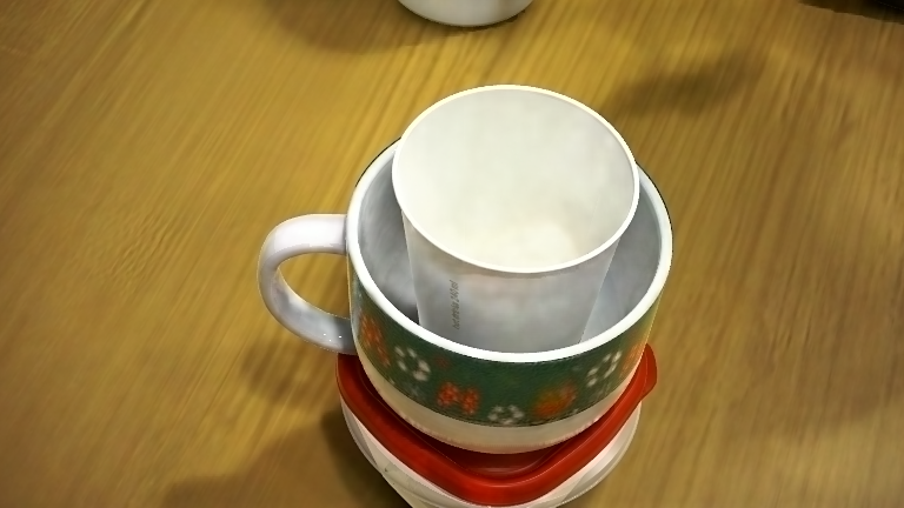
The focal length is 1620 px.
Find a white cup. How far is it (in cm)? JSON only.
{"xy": [494, 192], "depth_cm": 63.6}
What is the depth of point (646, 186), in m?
0.612
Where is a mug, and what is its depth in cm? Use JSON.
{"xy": [506, 394], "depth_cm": 57.5}
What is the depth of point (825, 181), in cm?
84.0
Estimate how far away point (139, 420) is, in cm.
72.9
